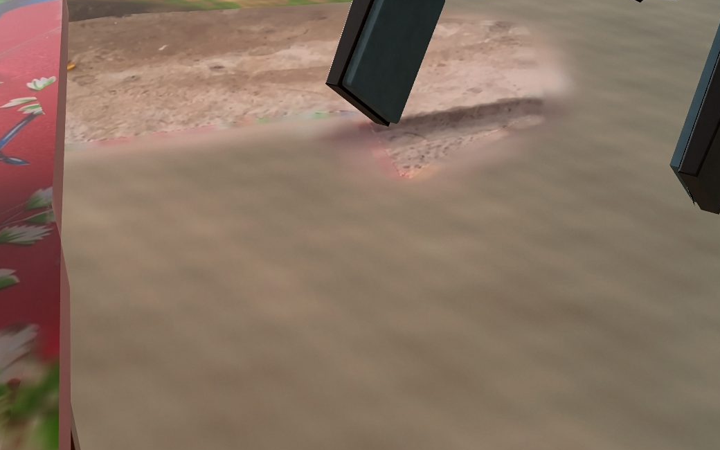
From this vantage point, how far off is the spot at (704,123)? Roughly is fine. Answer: 9 inches
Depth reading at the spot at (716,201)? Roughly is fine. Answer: 9 inches
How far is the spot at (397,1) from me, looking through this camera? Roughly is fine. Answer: 11 inches
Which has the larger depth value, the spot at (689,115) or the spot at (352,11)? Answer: the spot at (352,11)
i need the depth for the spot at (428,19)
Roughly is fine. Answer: 11 inches
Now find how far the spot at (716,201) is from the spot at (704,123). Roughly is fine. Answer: 1 inch
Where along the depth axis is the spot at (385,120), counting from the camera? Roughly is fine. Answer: 11 inches
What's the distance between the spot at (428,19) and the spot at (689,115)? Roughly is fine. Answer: 3 inches
